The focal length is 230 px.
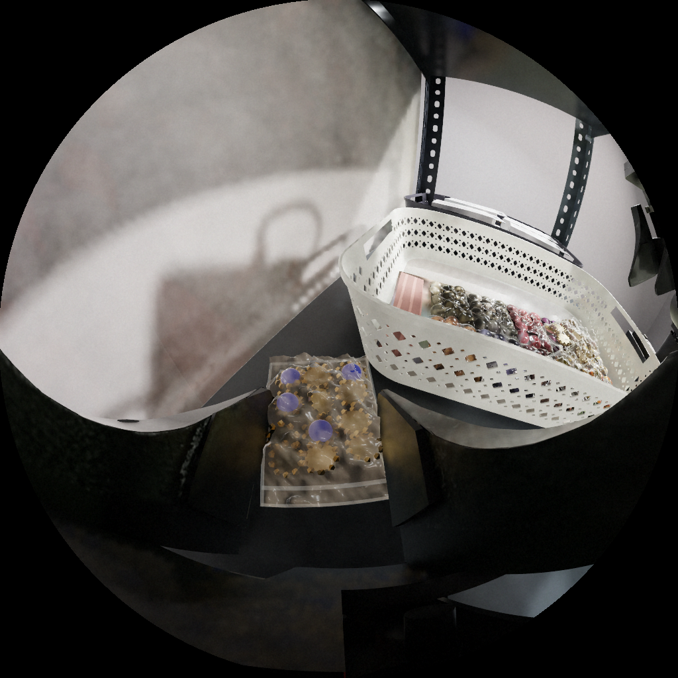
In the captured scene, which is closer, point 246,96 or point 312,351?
point 246,96

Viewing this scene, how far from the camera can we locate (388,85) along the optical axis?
0.175 m

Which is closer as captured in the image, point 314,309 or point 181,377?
point 181,377

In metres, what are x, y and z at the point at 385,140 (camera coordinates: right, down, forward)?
(0.064, -0.273, 0.237)

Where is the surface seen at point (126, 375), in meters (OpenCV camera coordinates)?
(-0.113, 0.019, 0.087)

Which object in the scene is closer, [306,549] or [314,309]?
[306,549]

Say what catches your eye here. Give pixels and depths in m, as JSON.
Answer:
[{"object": "clear packet", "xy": [559, 334], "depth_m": 0.143}, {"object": "white basket", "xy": [429, 329], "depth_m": 0.095}]

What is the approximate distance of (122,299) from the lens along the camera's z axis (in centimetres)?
7.6

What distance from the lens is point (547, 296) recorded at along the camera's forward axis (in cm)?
24.4

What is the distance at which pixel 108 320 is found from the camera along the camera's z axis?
7.2cm

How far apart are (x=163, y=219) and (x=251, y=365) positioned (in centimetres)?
11.2

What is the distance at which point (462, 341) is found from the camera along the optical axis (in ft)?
0.301

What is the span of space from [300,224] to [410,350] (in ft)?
0.448

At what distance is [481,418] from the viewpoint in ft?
0.420

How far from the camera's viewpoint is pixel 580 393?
7.6 cm

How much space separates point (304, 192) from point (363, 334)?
125 millimetres

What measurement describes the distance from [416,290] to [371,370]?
4.45 inches

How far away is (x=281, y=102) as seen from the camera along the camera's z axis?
9.5 cm
